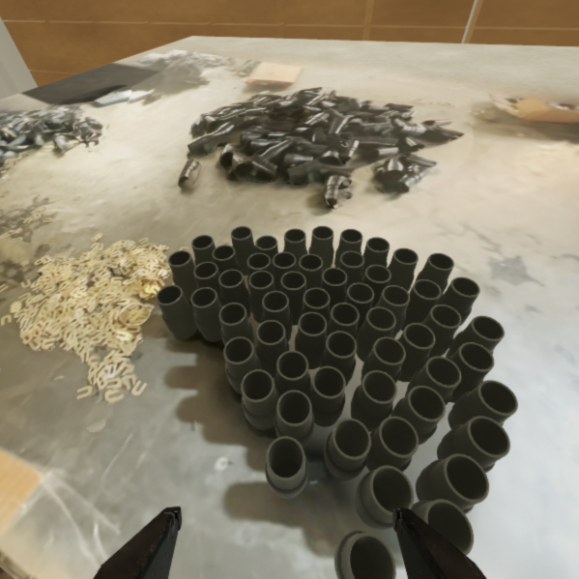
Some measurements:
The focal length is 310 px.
Measured left/right from the fingertips, the upright dark grey fitting near (299, 417) sits 0.5 inches right.
Distance from the fingertips to the spot at (242, 299): 7.6 inches.
The gap between the jaw tips and the spot at (469, 413) is about 6.6 inches.
I need to move sideways to line up with the spot at (390, 384), and the move is 2.7 inches right.
